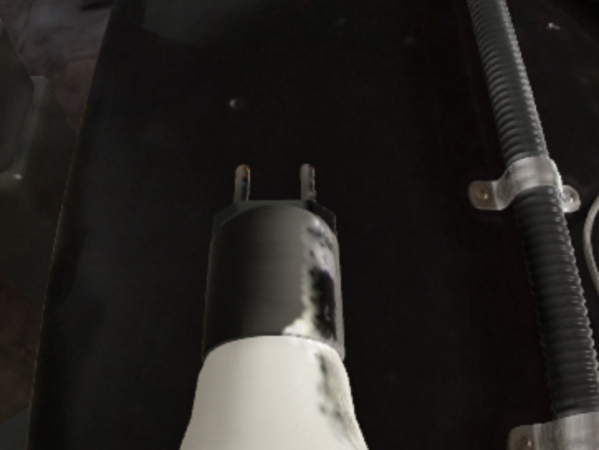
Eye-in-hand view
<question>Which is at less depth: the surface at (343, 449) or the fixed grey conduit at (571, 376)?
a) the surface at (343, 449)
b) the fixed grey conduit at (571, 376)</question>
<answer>a</answer>
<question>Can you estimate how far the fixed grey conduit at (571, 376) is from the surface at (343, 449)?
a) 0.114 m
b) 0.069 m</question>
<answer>a</answer>
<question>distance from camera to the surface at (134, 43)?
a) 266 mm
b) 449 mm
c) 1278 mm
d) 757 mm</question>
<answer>a</answer>
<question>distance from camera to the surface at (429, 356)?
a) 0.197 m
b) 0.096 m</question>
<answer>a</answer>
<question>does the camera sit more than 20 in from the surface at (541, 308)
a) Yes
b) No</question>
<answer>b</answer>
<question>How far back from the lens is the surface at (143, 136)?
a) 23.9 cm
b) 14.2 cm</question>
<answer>a</answer>
